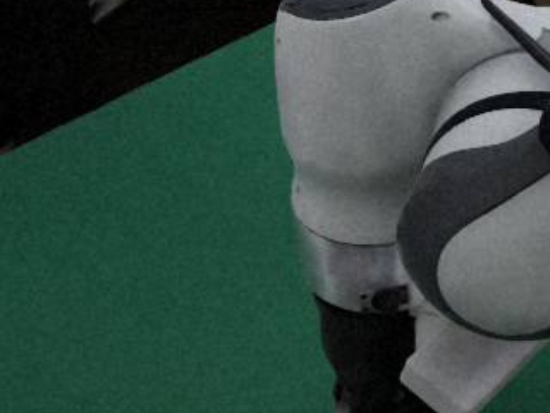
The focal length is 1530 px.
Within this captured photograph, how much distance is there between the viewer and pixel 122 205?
1.267m

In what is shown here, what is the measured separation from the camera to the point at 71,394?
113.8 cm

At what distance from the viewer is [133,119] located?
1.339 metres

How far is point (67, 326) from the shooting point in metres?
1.185

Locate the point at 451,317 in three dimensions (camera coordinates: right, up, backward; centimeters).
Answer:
(7.8, -4.9, -67.1)

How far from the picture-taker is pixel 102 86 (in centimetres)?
208.0

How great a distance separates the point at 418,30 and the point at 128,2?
1369mm

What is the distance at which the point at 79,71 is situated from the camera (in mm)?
2032

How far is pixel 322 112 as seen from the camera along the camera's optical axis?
0.724 metres

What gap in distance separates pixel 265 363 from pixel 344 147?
446 mm

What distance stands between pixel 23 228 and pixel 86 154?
9.6 cm

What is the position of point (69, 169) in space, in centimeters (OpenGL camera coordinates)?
(-17.2, 3.1, -130.0)

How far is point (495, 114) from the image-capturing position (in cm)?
67.0

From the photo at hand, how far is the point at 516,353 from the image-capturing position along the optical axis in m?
0.766

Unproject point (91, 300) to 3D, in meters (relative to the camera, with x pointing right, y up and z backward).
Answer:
(-0.142, -0.073, -1.200)
